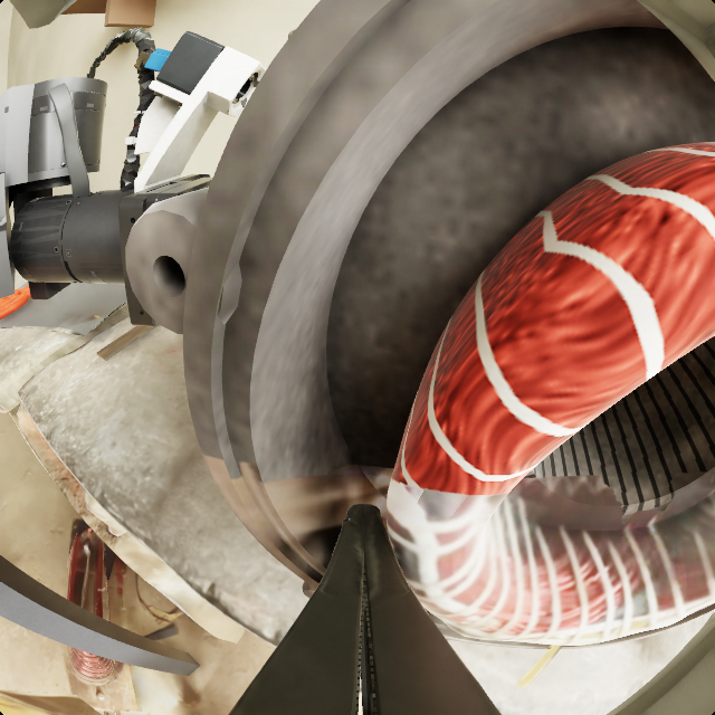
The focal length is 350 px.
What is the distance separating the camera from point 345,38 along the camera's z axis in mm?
20

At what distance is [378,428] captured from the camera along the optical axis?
10.1cm

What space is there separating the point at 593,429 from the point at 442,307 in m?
0.11

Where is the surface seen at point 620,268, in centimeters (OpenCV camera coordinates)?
(2.8, -1.0, 2.9)

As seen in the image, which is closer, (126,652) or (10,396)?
(10,396)

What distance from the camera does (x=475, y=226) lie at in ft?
0.21

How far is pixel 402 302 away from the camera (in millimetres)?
77

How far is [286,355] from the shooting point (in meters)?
0.06

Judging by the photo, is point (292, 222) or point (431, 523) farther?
point (431, 523)

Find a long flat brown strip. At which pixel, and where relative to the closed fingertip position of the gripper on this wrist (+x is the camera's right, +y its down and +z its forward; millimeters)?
(101,353), offset (-264, -51, 194)

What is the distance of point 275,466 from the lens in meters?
0.07

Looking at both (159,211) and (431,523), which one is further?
(431,523)

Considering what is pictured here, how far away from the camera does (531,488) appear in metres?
0.10

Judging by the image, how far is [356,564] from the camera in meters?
0.07

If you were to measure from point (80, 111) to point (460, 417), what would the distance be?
22.7 cm

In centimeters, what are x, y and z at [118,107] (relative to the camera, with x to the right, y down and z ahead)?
(-76.6, -80.1, 71.8)

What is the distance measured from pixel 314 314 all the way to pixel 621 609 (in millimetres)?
146

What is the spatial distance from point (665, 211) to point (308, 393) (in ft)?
0.26
